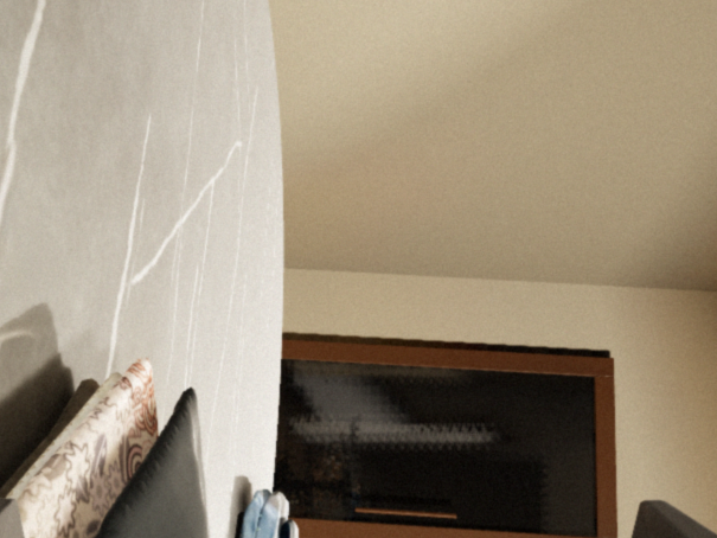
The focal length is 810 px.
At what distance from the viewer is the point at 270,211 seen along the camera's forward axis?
1.234 meters

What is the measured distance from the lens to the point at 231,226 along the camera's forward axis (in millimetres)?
927

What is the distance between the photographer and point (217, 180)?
32.94 inches

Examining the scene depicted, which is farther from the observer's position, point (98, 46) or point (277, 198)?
point (277, 198)

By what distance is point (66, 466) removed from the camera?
34.1cm

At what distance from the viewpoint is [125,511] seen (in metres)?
0.345

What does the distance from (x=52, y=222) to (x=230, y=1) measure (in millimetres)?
497

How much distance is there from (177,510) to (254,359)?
75.5 centimetres

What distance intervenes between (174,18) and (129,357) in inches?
10.64

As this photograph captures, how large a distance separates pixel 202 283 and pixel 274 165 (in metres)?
0.487

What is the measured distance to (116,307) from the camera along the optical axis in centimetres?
53.9

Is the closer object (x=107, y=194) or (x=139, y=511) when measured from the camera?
(x=139, y=511)

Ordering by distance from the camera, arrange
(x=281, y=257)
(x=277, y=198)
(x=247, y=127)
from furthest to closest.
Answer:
(x=281, y=257) → (x=277, y=198) → (x=247, y=127)

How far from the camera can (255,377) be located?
3.831 ft

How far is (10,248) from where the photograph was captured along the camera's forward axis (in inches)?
15.01

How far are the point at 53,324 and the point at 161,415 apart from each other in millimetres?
248

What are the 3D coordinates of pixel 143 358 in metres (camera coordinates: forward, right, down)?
(0.460, -0.121, 0.051)

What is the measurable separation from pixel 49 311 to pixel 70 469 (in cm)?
11.5

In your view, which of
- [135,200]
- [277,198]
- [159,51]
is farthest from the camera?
[277,198]

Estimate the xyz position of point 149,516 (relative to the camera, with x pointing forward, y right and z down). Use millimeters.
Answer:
(364, -94, 111)

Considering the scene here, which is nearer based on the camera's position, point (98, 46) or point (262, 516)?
point (98, 46)

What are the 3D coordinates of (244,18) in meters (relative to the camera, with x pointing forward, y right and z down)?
(0.939, -0.131, -0.289)

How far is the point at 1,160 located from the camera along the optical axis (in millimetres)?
369
